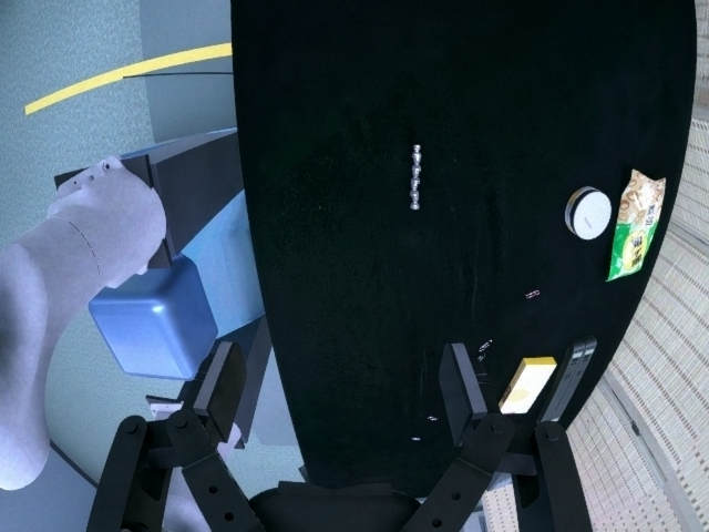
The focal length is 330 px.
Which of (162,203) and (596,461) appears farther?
(596,461)

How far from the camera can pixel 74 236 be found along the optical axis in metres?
0.255

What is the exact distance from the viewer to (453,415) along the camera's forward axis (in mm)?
112

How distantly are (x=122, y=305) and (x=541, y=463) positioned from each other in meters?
0.612

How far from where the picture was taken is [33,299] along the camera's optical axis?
19.4cm

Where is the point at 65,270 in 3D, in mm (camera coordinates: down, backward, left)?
(5, -234, 279)

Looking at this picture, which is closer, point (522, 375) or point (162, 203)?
point (162, 203)

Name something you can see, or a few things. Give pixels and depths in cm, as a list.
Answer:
- segmented rod (415, 178): 38.1 cm
- long dark grey box (571, 360): 53.0 cm

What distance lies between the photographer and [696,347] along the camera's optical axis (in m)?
0.500

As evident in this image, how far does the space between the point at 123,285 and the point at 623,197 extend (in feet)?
2.835

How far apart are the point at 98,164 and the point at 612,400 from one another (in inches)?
50.07

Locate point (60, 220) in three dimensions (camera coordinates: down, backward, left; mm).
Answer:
(-49, -252, 315)

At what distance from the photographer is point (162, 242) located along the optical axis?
16.46 inches

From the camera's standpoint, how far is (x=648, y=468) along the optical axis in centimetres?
49.0

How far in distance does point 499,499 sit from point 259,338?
1.318 m

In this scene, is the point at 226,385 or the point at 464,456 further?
the point at 226,385

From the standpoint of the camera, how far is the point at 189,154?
46.9cm

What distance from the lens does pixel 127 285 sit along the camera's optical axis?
0.510 m
